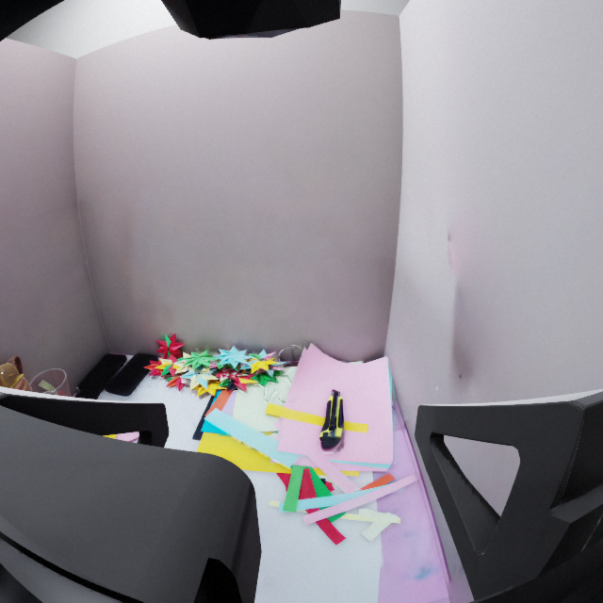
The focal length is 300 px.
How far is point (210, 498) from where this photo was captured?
25 millimetres

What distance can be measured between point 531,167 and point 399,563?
511 millimetres

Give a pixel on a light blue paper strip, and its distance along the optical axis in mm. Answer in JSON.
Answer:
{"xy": [246, 432], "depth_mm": 540}

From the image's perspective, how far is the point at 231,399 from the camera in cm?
63.3

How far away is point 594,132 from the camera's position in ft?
0.393

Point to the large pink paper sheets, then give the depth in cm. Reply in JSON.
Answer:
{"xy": [315, 368], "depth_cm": 70.6}

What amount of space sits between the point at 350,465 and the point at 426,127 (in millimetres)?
599

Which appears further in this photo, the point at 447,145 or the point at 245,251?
the point at 245,251

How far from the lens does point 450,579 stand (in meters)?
0.261

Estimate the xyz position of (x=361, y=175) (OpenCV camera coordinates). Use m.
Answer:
(0.125, -0.263, 0.592)

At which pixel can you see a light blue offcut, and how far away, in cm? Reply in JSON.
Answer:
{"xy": [318, 501], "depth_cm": 41.1}

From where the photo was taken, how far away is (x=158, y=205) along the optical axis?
0.623m

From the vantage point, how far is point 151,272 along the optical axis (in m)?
0.690

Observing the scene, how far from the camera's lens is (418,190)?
0.499 metres

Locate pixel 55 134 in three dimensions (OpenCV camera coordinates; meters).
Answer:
(-0.583, -0.396, 0.475)

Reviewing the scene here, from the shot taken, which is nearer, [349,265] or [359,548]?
[359,548]

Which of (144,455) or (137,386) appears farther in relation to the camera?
(137,386)

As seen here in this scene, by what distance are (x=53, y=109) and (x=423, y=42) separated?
799 mm

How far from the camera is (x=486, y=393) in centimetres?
29.0

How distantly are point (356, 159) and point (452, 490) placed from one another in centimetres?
61.9
